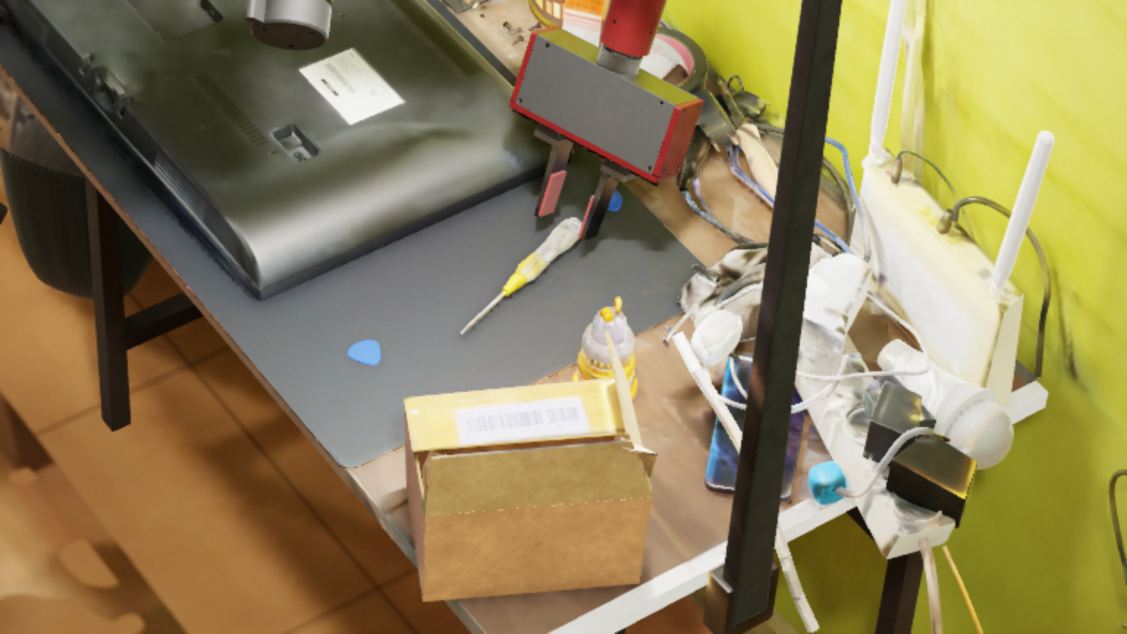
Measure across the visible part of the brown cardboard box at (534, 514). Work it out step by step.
Real size ≈ 16.8 cm
Edge pixels: (524, 386), (541, 591)
Apparent size = √((541 - 524)² + (591 - 386)²) = 206 px
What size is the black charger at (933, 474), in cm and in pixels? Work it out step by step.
Real size ≈ 6.8 cm
Edge pixels: (896, 454), (969, 495)
Apparent size = √((969 - 896)² + (495 - 454)²) = 84 px
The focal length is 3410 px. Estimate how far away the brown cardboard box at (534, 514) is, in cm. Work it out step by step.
Distance = focal length × real size / apparent size = 3410 × 16.8 / 206 = 278.1 cm
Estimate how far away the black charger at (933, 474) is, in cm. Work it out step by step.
Distance = focal length × real size / apparent size = 3410 × 6.8 / 84 = 276.0 cm
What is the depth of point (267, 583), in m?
3.69
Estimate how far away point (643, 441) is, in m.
2.90
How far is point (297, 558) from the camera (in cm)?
371.9
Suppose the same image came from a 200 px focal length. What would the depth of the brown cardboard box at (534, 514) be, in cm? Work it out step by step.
Distance = focal length × real size / apparent size = 200 × 16.8 / 206 = 16.3 cm
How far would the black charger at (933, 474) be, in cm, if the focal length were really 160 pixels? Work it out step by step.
Distance = focal length × real size / apparent size = 160 × 6.8 / 84 = 13.0 cm
